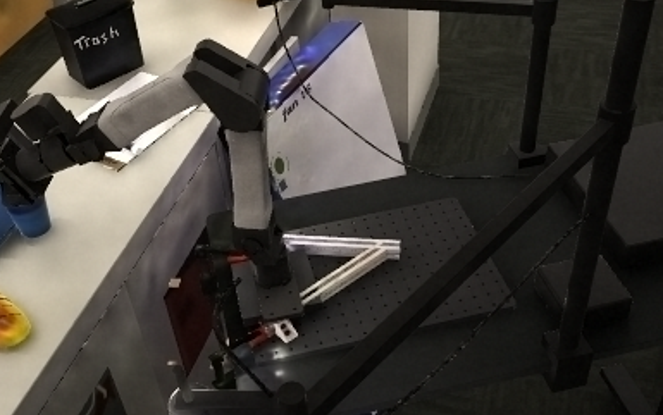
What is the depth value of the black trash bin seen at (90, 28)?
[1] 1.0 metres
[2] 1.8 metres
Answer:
2
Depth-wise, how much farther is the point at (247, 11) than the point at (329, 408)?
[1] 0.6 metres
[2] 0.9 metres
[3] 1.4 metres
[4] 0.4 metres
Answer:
3
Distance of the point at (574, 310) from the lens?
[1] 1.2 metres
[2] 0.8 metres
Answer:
1
